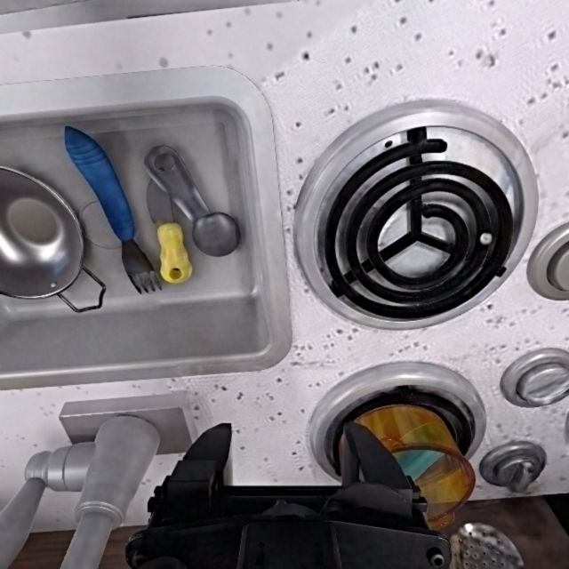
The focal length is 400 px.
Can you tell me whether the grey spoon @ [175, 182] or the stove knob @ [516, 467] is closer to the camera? the grey spoon
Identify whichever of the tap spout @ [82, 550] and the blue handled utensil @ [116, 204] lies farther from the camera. the blue handled utensil
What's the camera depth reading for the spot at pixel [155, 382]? 0.284 m
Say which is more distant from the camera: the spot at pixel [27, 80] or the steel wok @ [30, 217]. the steel wok @ [30, 217]
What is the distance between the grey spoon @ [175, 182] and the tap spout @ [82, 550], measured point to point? 0.224 m
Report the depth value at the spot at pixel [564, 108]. 0.201 m
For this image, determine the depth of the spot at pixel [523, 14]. 0.181 m
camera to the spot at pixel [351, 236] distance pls 0.212 m
